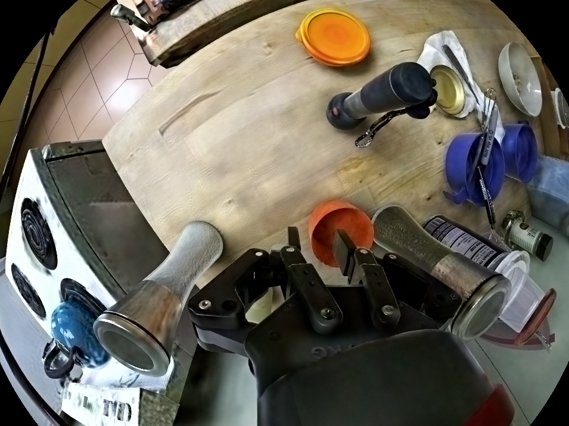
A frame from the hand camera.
Horizontally speaking, is the orange lid at pixel <339, 32> right of the tool tip? True or false? True
Horizontally speaking, is the blue bowl at pixel <513, 162> right of the tool tip? True or false? True
Horizontally speaking, is the yellow lid at pixel <454, 90> right of the tool tip? True or false? True
Horizontally speaking, is the pocket flashlight at pixel <342, 108> right of the tool tip? True or false? True
Horizontally speaking, is the spot at <213, 138> right of the tool tip? True or false? False
Horizontally speaking, is the spot at <186, 56> right of the tool tip? True or false? False
